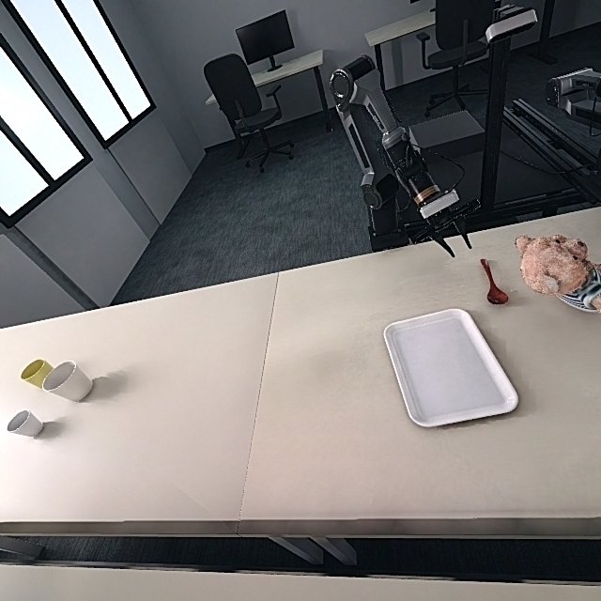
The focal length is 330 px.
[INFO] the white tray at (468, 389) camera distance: 64.7 centimeters
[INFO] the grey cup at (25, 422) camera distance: 88.0 centimeters
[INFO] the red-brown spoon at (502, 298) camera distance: 76.1 centimeters
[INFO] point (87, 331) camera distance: 119.9 centimeters
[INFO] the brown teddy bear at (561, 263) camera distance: 58.8 centimeters
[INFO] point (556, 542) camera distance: 100.7 centimeters
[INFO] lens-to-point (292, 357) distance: 83.7 centimeters
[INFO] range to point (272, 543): 122.7 centimeters
